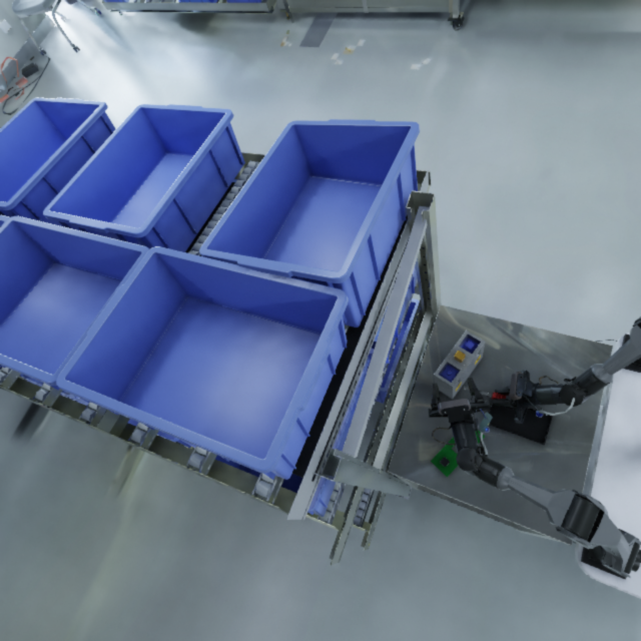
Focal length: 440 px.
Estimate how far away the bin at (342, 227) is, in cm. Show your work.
Real span ≈ 38.3 cm
Edge pixels: (258, 165), (398, 232)
Span in pixels = √((398 - 258)² + (232 - 165)²) = 155 px
Depth = focal length × real span / span in pixels = 440 × 38.3 / 155 = 108.7 cm
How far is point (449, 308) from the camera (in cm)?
156.2
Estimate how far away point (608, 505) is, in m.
1.267
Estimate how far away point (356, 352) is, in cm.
95.5
